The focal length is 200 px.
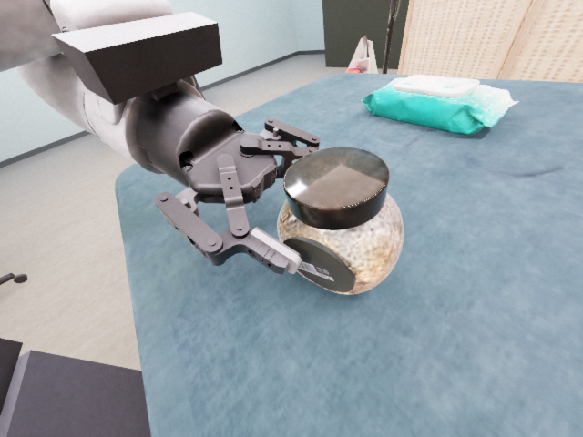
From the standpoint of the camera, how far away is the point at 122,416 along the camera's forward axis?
235mm

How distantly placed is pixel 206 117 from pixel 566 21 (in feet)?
3.66

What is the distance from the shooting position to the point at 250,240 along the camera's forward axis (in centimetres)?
13.2

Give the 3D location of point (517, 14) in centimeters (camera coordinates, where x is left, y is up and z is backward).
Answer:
(-74.9, 67.7, -66.5)

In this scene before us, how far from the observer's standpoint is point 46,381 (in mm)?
190

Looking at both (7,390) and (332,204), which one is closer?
(332,204)

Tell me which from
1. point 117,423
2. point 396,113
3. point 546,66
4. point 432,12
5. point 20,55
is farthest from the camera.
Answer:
point 432,12

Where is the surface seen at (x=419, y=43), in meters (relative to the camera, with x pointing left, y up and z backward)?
(-0.619, 0.848, -0.972)

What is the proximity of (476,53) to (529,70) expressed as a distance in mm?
198

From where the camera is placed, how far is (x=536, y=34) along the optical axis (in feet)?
2.15

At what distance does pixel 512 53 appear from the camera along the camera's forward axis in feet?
2.35

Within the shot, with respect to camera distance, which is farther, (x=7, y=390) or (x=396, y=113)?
(x=396, y=113)

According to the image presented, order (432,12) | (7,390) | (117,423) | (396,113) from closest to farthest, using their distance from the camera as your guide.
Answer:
(7,390) < (117,423) < (396,113) < (432,12)

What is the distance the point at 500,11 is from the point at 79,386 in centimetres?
140.4

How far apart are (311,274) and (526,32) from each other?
1134 mm

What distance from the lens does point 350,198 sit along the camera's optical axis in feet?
0.35

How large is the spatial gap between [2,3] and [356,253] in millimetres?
245

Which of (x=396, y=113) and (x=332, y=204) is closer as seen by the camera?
(x=332, y=204)

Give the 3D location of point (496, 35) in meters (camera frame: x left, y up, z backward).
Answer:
(-0.752, 0.669, -0.735)

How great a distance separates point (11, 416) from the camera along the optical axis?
158 millimetres

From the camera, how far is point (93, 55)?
99 mm

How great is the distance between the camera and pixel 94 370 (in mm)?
237

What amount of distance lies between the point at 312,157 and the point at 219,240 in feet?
0.28
